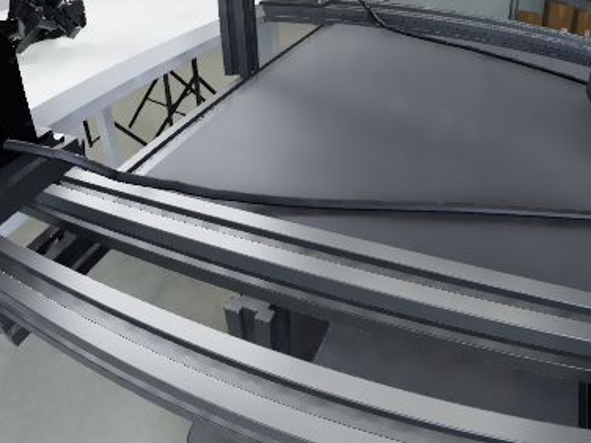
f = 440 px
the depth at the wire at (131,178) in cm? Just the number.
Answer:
23.1
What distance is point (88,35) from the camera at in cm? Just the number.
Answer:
57.1
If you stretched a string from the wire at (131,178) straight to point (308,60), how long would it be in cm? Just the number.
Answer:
31.8
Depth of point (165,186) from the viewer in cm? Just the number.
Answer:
24.4
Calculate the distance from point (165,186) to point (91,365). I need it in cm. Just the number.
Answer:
11.2
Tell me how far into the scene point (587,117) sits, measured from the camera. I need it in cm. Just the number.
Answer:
37.2
